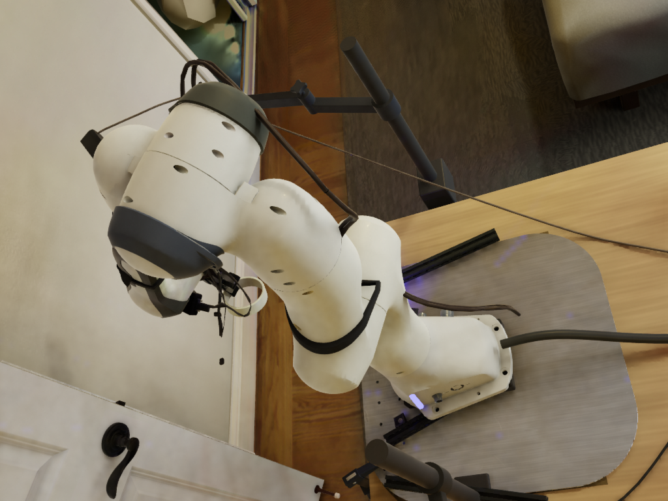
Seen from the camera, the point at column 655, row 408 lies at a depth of 1.07 m.
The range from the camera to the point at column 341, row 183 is 2.55 m.
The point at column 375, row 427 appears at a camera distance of 1.25 m.
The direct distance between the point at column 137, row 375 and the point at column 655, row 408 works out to 1.27 m.
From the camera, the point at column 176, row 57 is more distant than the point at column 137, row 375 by 0.59 m.
